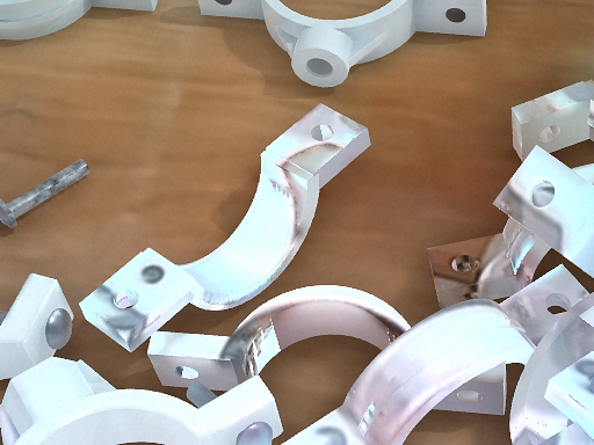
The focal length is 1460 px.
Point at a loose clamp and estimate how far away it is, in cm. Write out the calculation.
Pixel: (345, 311)
Endpoints: (154, 368), (390, 306)
Apparent size = √((390 - 154)² + (368 - 306)²) = 244 px
Physical size ≈ 6.0 cm
Distance from the camera = focal length × physical size / apparent size = 1460 × 6.0 / 244 = 35.9 cm
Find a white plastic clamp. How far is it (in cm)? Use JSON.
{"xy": [357, 37], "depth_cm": 40.9}
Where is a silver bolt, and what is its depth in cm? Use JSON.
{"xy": [13, 208], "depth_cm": 39.6}
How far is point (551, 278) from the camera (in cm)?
35.9
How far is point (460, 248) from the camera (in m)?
0.37
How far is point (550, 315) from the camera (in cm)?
35.3
